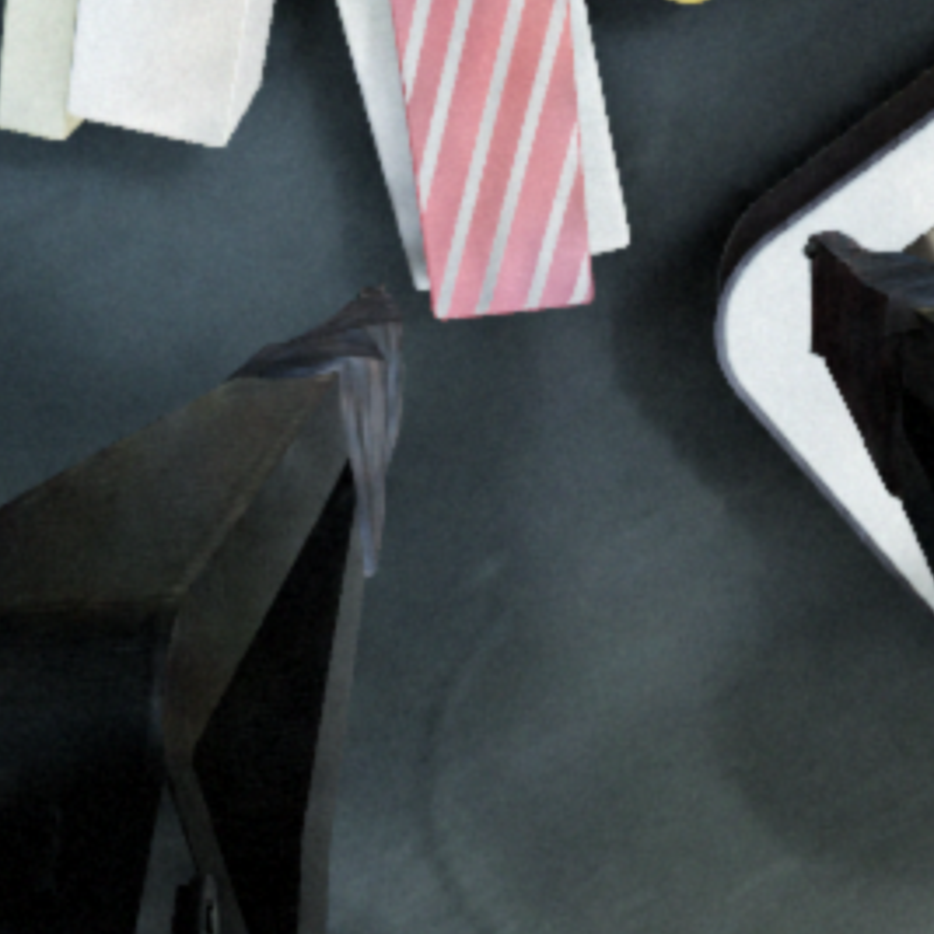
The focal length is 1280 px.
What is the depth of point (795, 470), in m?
0.253
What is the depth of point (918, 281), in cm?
12.6
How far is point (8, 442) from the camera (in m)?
0.238
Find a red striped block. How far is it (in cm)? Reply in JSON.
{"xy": [519, 96], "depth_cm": 18.4}
